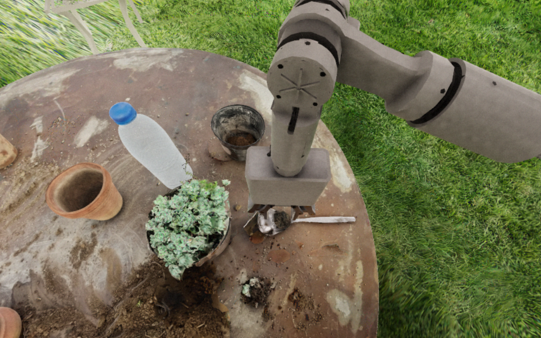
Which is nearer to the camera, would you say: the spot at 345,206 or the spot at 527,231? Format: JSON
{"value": "spot at 345,206"}
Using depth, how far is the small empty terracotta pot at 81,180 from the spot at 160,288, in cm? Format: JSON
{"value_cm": 28.0}
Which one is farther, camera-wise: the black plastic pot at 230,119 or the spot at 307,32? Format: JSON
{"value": "black plastic pot at 230,119"}
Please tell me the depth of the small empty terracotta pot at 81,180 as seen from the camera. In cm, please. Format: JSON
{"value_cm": 49.2}
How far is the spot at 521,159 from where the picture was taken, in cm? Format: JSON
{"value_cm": 19.4}
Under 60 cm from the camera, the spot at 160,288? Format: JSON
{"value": true}
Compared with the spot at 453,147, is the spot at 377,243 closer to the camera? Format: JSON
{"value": true}
